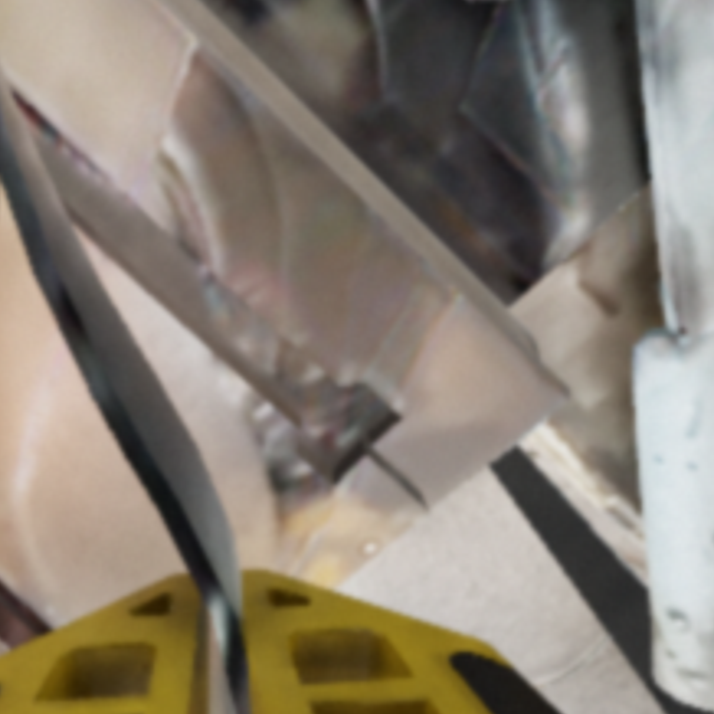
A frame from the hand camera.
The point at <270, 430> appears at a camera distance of thirteen centimetres.
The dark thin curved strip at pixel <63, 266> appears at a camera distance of six centimetres.
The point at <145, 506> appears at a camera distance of thirteen centimetres.
